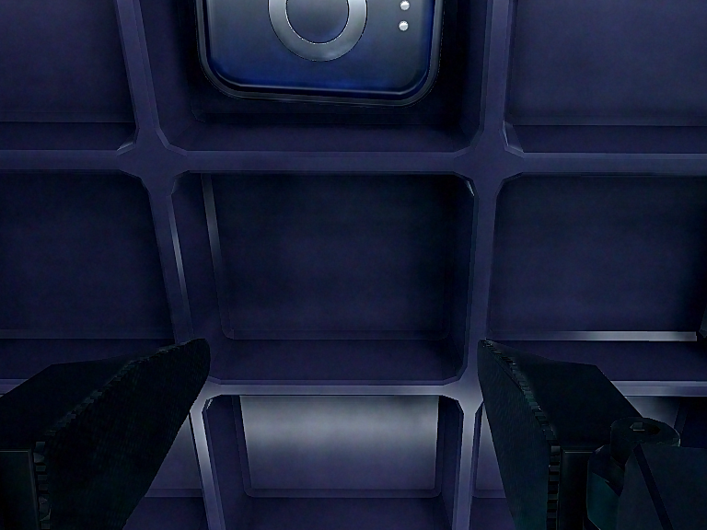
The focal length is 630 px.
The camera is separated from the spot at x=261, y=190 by 15.8 centimeters.
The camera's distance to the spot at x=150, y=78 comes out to 13.0 centimeters.
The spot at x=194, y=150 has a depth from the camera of 13.6 centimeters.
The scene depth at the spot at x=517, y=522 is 8.3 centimeters.
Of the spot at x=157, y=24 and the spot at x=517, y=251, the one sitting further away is the spot at x=517, y=251.
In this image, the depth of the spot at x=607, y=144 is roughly 13.4 centimeters.
